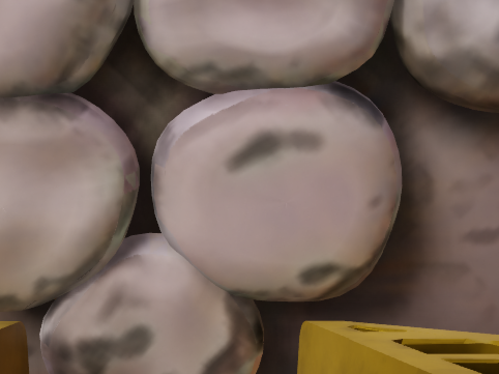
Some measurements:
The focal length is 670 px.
(1) teleop here, will the white dough ball seen at (263, 199) fit between the pads at 0.021 m open?
Solution: no
(2) What's the depth of the white dough ball seen at (263, 199) in this frame? Measure in m. Use a full sentence.
Solution: Relative to the camera, the white dough ball seen at (263, 199) sits at a depth of 0.086 m.
